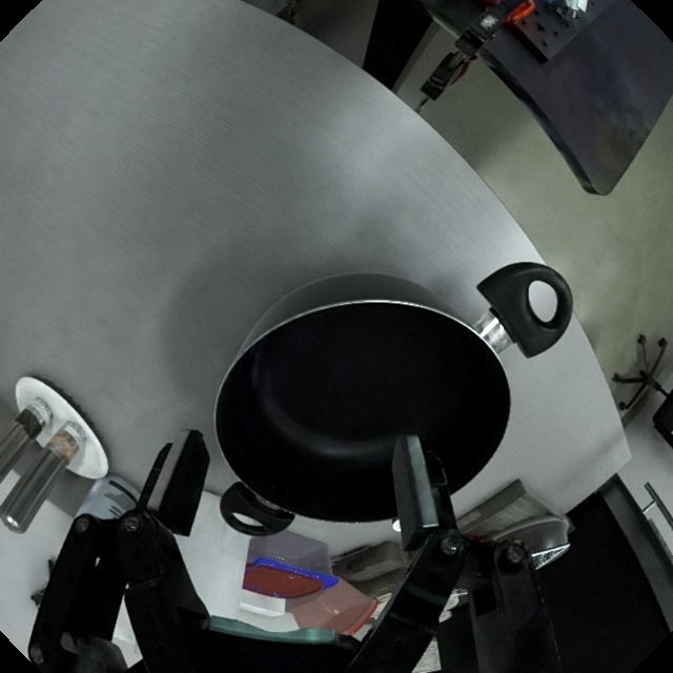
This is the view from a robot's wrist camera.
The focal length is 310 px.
Operator: Report the point-to-point distance between the black pot seen at 289,453 and the red lid seen at 280,577. (in inches)
Robot: 11.6 inches
Operator: Now find how far the appliance door seen at 615,491 is from the spot at pixel 195,339. (in inches)
Robot: 38.0 inches
Operator: is the red lid seen at 280,577 more distant from the lens than the black pot seen at 289,453
Reply YES or NO.
Robot: YES
